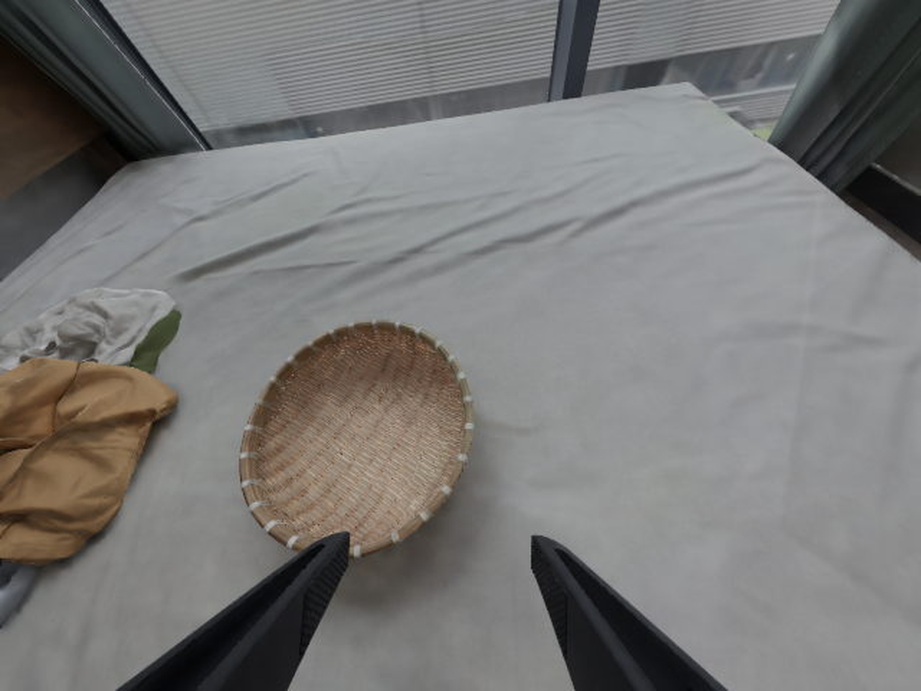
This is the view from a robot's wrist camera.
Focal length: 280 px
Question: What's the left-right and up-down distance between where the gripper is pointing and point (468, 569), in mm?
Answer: 22 mm right, 165 mm down

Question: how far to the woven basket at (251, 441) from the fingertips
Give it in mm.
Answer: Approximately 352 mm

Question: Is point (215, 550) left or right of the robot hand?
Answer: Left

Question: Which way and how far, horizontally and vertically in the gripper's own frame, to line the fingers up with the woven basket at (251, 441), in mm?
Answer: 236 mm left, 31 mm down

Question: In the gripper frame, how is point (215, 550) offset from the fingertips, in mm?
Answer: 292 mm left, 170 mm down, 288 mm forward

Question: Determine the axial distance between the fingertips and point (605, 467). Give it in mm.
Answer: Approximately 264 mm

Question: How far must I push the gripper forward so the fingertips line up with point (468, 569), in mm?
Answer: Approximately 238 mm

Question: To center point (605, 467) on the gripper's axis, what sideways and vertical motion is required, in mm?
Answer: 194 mm right, 67 mm down

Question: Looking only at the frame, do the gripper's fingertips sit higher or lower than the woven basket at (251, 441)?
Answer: Lower

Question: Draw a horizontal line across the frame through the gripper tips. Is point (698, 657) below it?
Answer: Yes

